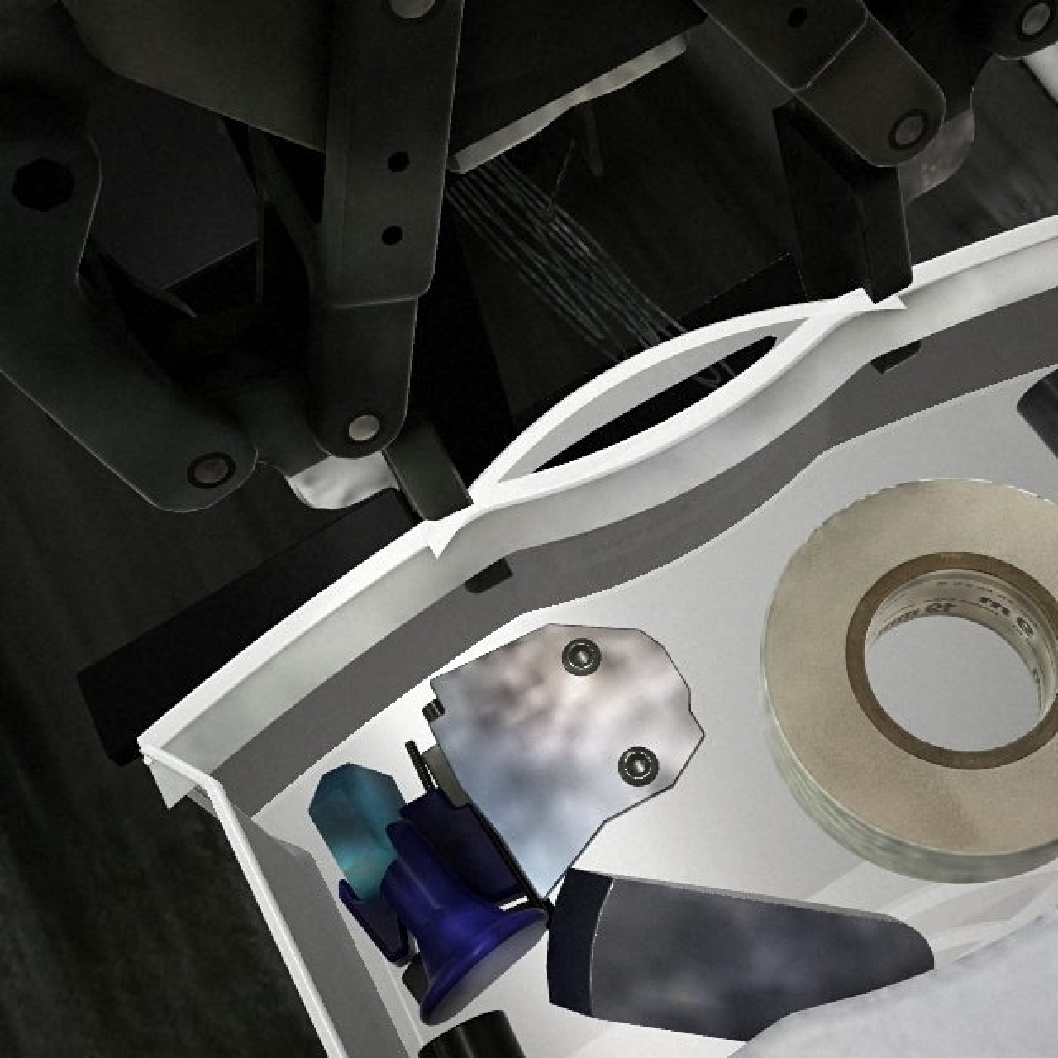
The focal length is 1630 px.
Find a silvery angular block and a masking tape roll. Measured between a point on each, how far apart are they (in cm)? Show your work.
Silvery angular block: at (549, 776), depth ≈ 23.0 cm
Masking tape roll: at (886, 805), depth ≈ 21.6 cm
Difference in the image plane ≈ 4.4 cm
Depth difference = 23.0 - 21.6 = 1.4 cm
Total distance = √(difference in the image plane² + depth difference²) = √(4.4² + 1.4²) = 4.6 cm
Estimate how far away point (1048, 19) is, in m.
0.194
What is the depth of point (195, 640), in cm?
119.4
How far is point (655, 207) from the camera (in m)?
1.413
